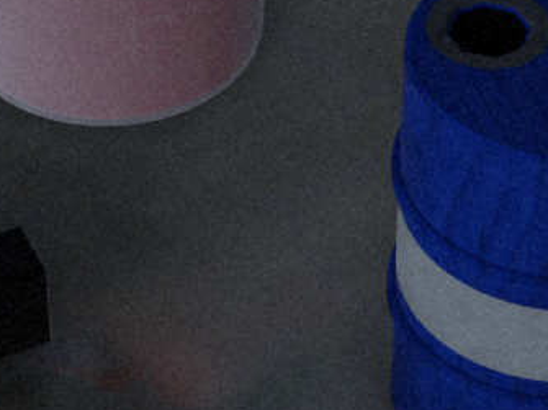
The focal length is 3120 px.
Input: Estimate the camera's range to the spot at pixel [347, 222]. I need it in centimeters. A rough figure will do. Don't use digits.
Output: Sixty-four centimetres.
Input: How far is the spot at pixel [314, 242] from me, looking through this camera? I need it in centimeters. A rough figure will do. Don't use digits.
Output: Sixty-three centimetres.
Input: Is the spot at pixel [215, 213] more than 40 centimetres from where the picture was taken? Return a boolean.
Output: True
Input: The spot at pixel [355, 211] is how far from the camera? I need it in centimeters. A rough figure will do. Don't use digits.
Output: Sixty-four centimetres.
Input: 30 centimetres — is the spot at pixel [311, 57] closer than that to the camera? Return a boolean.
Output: False
